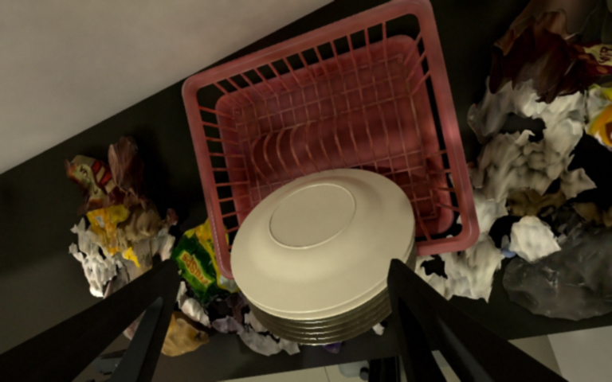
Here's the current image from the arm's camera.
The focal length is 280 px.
* **L/R offset from the jaws to the tissue at (551, 165):** 34 centimeters to the right
* **distance, fingertips to the pink plastic dish rack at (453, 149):** 29 centimeters
* **measured depth of the tissue at (551, 165):** 38 centimeters
* **nearer to end effector the white plate at (323, 254) vs the plate at (296, 341):** the white plate
